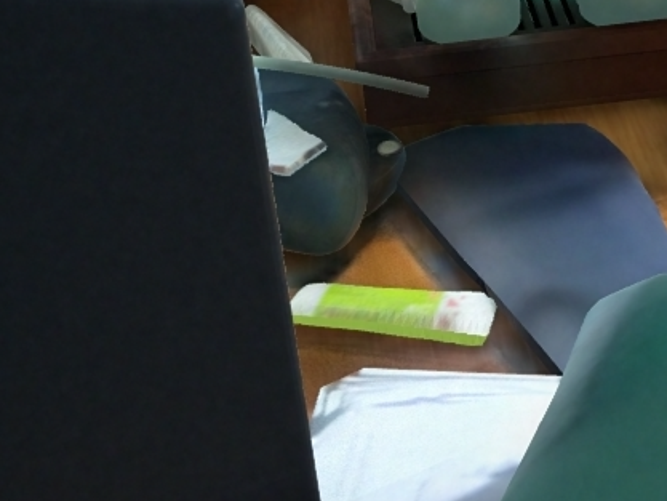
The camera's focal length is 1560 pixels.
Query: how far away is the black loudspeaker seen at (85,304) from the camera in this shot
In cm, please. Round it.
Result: roughly 49 centimetres
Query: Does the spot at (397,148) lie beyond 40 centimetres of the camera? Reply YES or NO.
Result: YES
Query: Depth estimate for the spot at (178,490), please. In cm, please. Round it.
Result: roughly 52 centimetres
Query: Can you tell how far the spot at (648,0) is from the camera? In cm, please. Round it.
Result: roughly 89 centimetres
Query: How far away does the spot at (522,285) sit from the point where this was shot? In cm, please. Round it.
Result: roughly 76 centimetres
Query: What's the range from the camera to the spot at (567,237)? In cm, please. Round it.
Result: roughly 79 centimetres
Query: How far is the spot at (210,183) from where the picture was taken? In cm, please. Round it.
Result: roughly 44 centimetres
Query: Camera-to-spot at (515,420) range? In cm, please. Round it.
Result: roughly 69 centimetres
